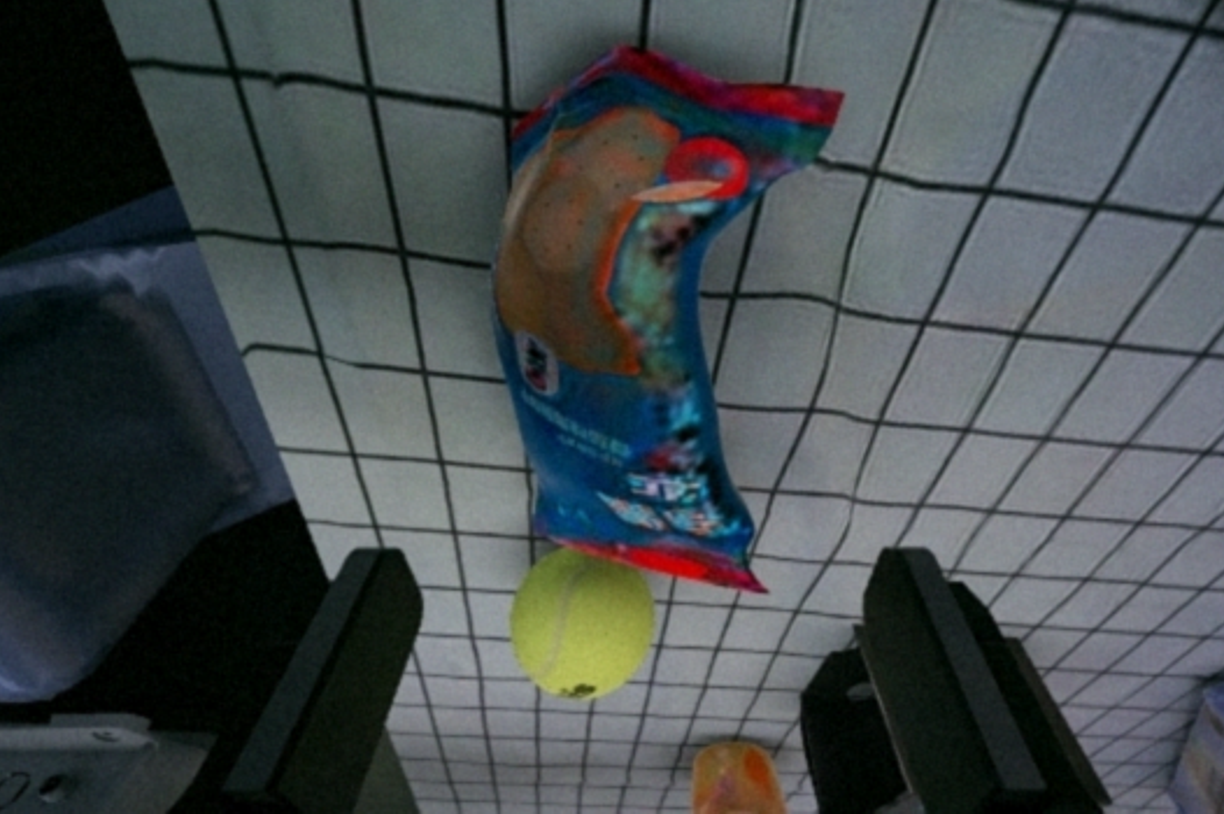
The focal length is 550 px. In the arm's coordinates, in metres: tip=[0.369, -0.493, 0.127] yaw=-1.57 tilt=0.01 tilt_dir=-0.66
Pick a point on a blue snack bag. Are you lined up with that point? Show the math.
Blue snack bag: at (662, 191)
Where the gripper would land: (646, 369)
Offset right in the picture ≈ 0.005 m
Offset up in the picture ≈ 0.049 m
Picture right, in the arm's axes = (cos(yaw), sin(yaw)) = (cos(-1.57), sin(-1.57)) = (0.001, -1.000)
Picture up, in the arm's axes = (-sin(yaw), cos(yaw)) = (1.000, 0.001)
Move = offset right × picture right + offset up × picture up = 0.005 × (0.001, -1.000) + 0.049 × (1.000, 0.001) = (0.049, -0.005) m
Target = tip + move = (0.369, -0.493) + (0.049, -0.005) = (0.418, -0.498) m
Length of the move = √(0.049² + (-0.005)²) = 0.049 m
Lined up (within 0.02 m)? 0.049 ≥ 0.02, so no
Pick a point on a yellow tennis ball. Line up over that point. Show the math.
Yellow tennis ball: at (599, 612)
Where the gripper would land: (646, 369)
Offset right in the picture ≈ -0.021 m
Offset up in the picture ≈ -0.123 m
Picture right, in the arm's axes = (cos(yaw), sin(yaw)) = (cos(-1.57), sin(-1.57)) = (0.001, -1.000)
Picture up, in the arm's axes = (-sin(yaw), cos(yaw)) = (1.000, 0.001)
Move = offset right × picture right + offset up × picture up = -0.021 × (0.001, -1.000) + (-0.123) × (1.000, 0.001) = (-0.123, 0.021) m
Target = tip + move = (0.369, -0.493) + (-0.123, 0.021) = (0.246, -0.472) m
Length of the move = √((-0.123)² + 0.021²) = 0.125 m
Lined up before moving (within 0.02 m)? 0.125 ≥ 0.02, so no
